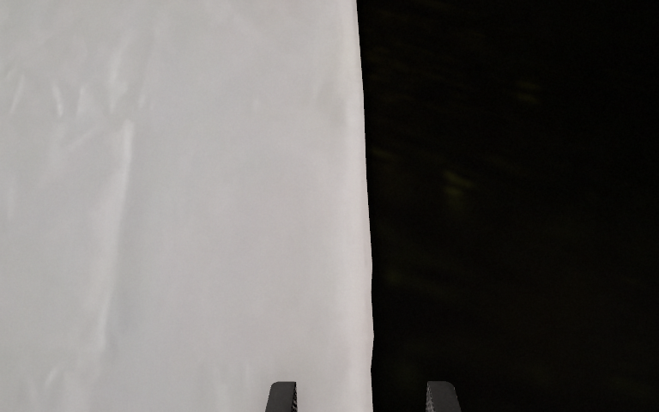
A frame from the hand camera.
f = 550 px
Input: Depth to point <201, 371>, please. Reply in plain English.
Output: Measured from the camera, point <201, 371> is 0.206 metres away.
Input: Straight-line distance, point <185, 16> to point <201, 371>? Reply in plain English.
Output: The vector from point <185, 16> to point <201, 371> has a length of 0.176 metres.
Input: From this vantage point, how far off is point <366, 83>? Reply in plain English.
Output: Point <366, 83> has a depth from the camera of 0.262 metres.
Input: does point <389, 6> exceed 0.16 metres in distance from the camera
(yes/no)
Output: Yes.
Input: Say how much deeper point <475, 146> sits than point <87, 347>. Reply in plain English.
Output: How much farther point <475, 146> is than point <87, 347> from the camera: 0.035 metres.
